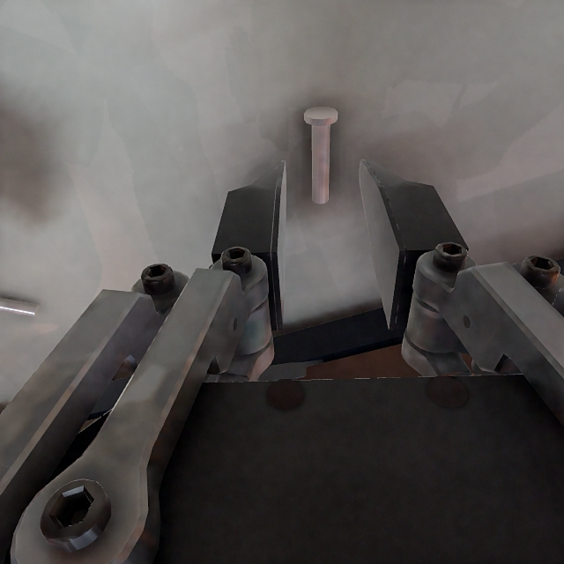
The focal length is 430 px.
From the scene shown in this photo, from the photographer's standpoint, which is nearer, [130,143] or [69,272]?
[130,143]

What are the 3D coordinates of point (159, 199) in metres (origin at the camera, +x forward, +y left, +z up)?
(0.154, 0.043, 0.029)

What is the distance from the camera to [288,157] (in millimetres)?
143

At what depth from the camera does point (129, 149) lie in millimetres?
142

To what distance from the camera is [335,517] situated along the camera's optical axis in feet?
0.135

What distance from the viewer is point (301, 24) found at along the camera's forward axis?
119mm

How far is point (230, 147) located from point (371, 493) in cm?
12.1

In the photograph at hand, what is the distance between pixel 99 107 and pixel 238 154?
0.045 meters

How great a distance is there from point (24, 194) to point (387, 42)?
13.1 centimetres

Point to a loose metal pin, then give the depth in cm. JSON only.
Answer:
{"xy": [318, 123], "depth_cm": 12.6}

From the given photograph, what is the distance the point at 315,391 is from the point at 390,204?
0.177ft

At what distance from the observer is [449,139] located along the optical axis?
0.138m

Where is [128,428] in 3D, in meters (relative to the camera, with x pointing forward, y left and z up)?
(0.042, 0.015, -0.014)

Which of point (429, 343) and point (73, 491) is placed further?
point (429, 343)

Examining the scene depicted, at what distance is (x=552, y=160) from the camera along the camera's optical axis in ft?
0.464

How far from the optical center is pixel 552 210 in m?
0.153

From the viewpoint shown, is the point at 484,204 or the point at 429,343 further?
the point at 484,204

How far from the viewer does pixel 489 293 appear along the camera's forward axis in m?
0.057
